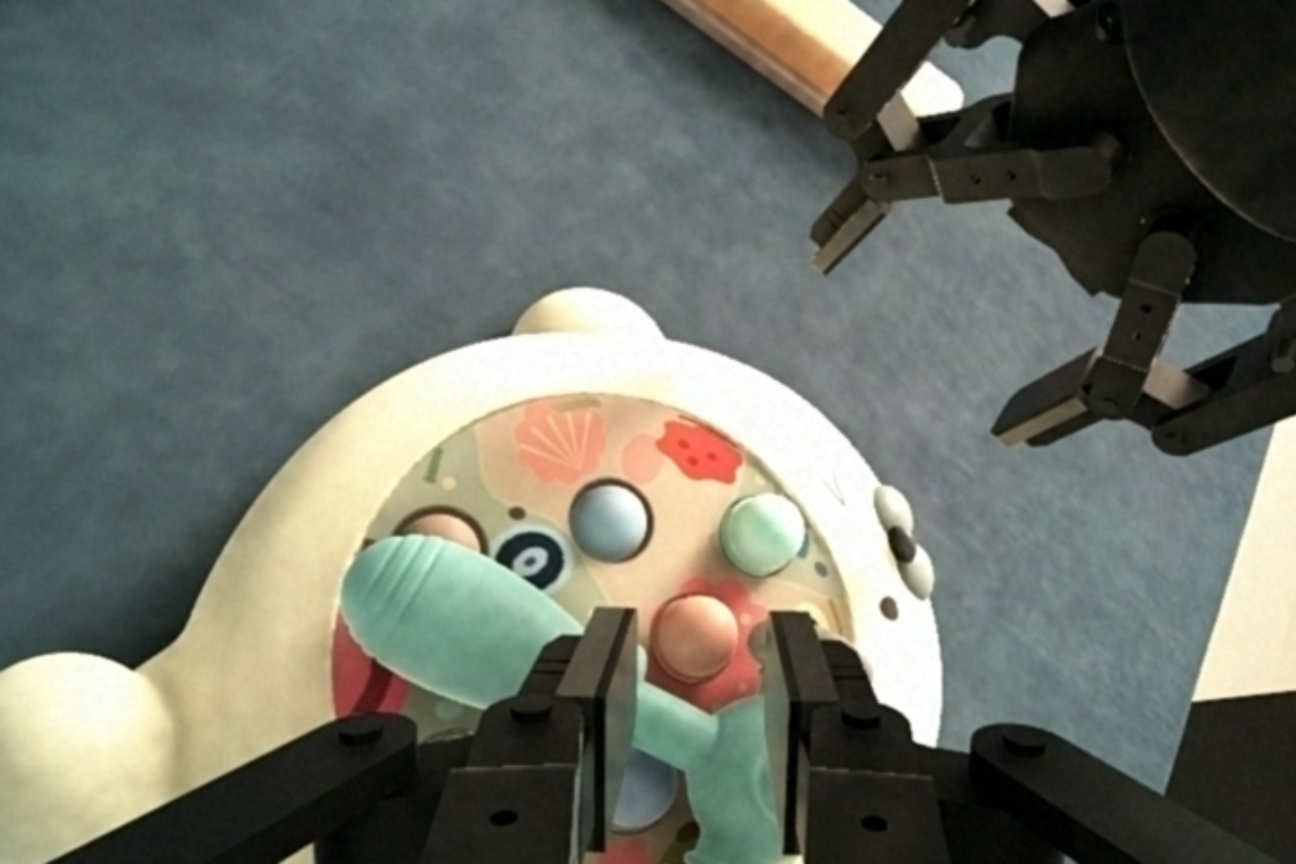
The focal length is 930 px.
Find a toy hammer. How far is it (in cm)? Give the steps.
Location: (401, 584)
Opposite edges: (417, 684), (490, 558)
Apparent size = sqrt((490 - 417)^2 + (684 - 558)^2) = 146 px
Actual size ≈ 3.0 cm
Depth = focal length * actual size / apparent size = 930 * 3.0 / 146 = 19.1 cm
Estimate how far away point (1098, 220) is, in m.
0.220
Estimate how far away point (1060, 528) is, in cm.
38.4
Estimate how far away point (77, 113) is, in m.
0.276
